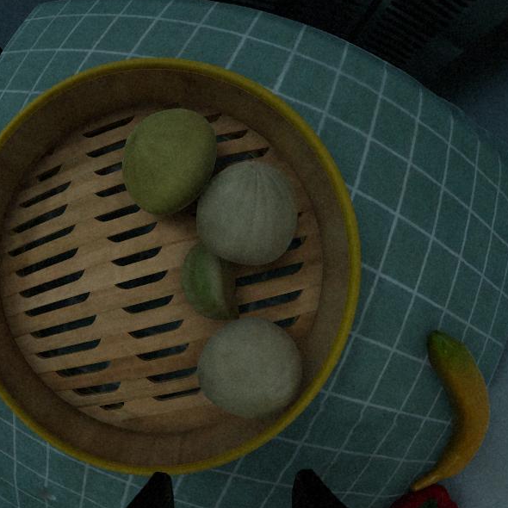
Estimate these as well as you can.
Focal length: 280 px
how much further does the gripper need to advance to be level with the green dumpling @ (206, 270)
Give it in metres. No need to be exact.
About 0.06 metres.
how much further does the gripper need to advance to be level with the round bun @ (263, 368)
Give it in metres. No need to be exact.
About 0.04 metres.
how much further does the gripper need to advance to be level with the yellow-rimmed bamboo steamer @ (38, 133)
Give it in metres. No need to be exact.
About 0.05 metres.
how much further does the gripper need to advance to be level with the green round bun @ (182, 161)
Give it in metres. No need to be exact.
About 0.03 metres.
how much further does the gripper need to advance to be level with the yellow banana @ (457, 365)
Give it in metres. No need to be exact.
About 0.08 metres.
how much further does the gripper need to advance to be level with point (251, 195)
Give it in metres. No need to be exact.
About 0.03 metres.
